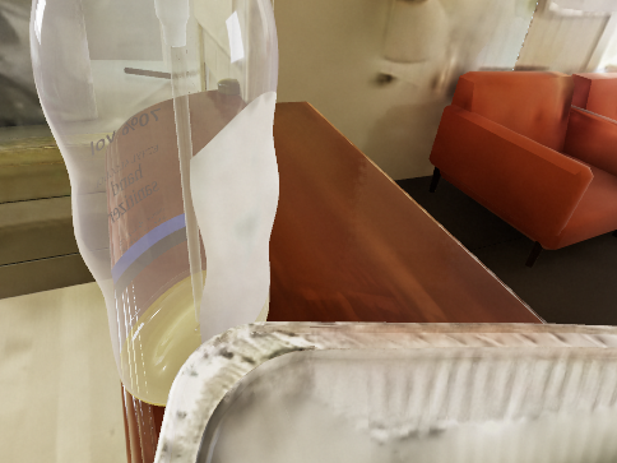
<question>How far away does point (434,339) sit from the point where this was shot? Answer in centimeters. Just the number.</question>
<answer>17.9</answer>
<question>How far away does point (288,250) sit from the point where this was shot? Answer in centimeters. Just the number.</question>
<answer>32.2</answer>
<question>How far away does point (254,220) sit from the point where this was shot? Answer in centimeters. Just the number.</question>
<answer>18.0</answer>
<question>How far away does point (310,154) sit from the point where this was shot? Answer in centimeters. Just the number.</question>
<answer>45.3</answer>
